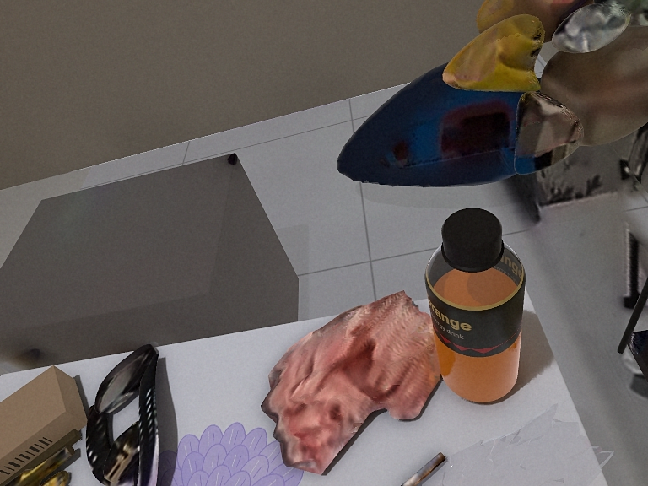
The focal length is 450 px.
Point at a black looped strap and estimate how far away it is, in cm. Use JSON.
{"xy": [126, 453], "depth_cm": 38.1}
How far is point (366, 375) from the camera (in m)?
0.350
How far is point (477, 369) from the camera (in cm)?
29.5
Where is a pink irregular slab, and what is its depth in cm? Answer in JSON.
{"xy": [316, 419], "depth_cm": 34.1}
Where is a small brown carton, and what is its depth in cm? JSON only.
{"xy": [24, 434], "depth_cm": 39.4}
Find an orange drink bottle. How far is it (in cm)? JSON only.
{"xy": [481, 300], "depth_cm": 24.5}
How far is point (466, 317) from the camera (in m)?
0.254
